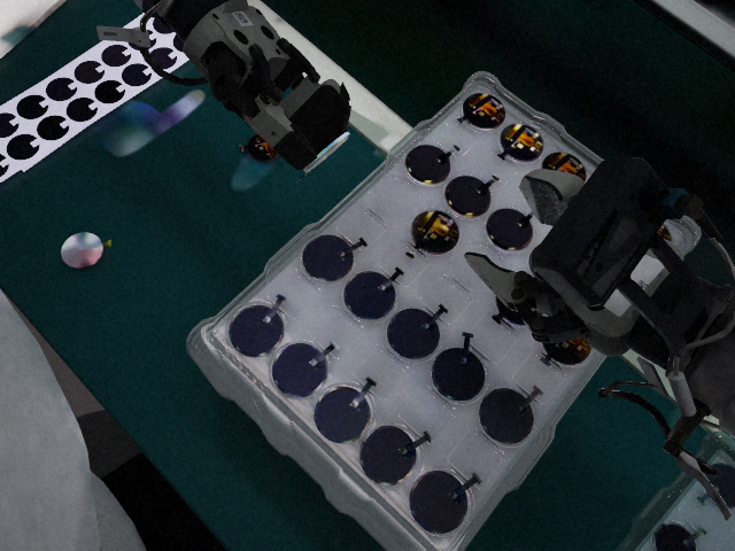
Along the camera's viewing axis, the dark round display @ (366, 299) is 51.2 cm out.
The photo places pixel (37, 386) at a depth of 15.7 cm.
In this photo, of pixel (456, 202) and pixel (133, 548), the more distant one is pixel (456, 202).
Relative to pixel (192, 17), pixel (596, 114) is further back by 40.6 cm.
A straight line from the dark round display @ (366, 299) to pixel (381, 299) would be 1.3 cm long.
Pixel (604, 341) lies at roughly 34.5 cm from the camera.
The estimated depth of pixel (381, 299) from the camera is 51.4 cm.
